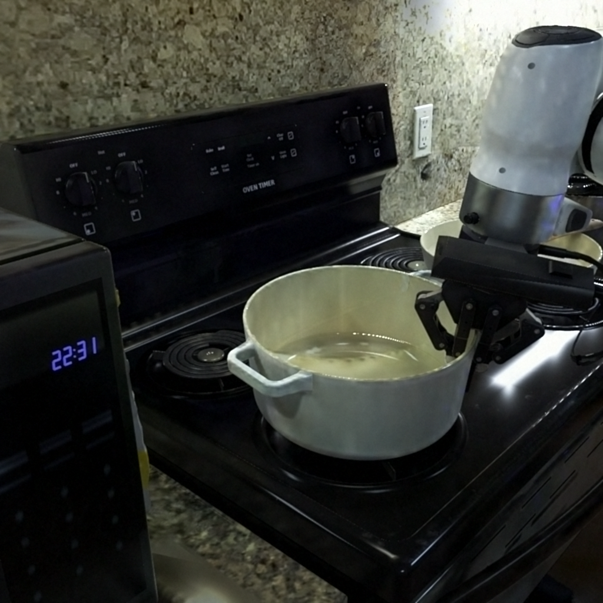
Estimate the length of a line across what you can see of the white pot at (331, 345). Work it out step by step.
Physical size ~ 23.2 cm
Edges: (228, 353), (469, 370)
Size in pixels = sqrt((469 - 228)**2 + (370 - 353)**2) = 242 px
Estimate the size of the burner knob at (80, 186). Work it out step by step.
Physical size ~ 4.4 cm
Edges: (80, 172), (80, 206)
Size in pixels = 206 - 172 = 34 px
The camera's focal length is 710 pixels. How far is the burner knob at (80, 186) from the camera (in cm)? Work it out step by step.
Depth = focal length * physical size / size in pixels = 710 * 4.4 / 34 = 91.9 cm
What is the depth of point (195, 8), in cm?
110.0
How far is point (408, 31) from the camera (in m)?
1.507
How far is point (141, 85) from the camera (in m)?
1.064
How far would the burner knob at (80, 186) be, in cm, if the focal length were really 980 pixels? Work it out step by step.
Depth = focal length * physical size / size in pixels = 980 * 4.4 / 34 = 126.8 cm
